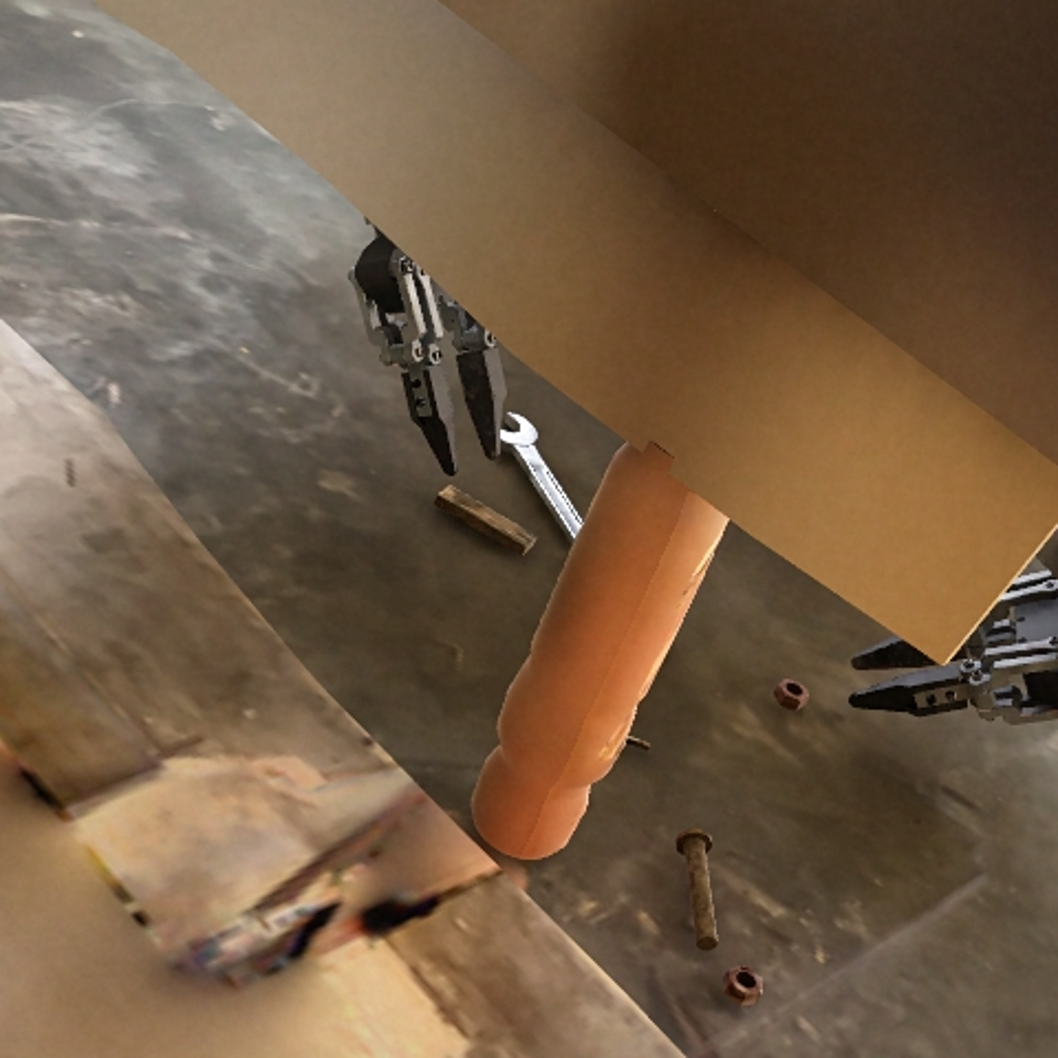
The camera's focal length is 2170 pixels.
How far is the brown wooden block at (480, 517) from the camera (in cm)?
119.9
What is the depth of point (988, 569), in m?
0.789
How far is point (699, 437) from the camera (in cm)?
85.9
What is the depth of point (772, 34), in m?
0.787
